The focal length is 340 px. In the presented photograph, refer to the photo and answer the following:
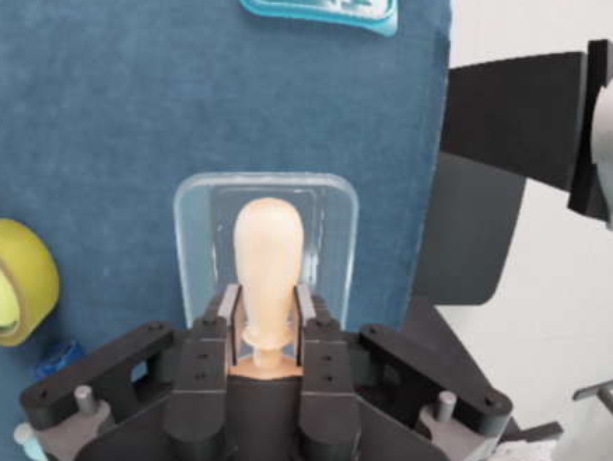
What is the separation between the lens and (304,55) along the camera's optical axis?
0.211 m

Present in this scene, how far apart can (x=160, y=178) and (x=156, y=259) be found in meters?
0.064

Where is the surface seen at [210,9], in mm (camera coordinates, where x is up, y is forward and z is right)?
(152, 193, -61)

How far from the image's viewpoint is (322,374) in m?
0.077

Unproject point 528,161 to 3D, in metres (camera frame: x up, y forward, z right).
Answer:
(0.080, 0.317, 0.242)

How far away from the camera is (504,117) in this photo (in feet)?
1.168

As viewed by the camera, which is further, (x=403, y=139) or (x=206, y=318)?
(x=403, y=139)

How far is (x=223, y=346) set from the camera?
0.287ft

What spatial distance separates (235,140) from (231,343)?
14.8 centimetres

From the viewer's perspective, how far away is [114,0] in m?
0.180

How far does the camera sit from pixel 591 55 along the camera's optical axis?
21.7cm

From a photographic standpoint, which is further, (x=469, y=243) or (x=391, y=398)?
(x=469, y=243)

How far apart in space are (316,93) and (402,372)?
18.6cm

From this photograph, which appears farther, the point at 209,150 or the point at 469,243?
the point at 469,243

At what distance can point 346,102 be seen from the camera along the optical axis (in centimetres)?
22.4

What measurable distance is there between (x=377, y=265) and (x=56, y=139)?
271 mm

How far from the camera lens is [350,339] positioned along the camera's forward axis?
0.115m
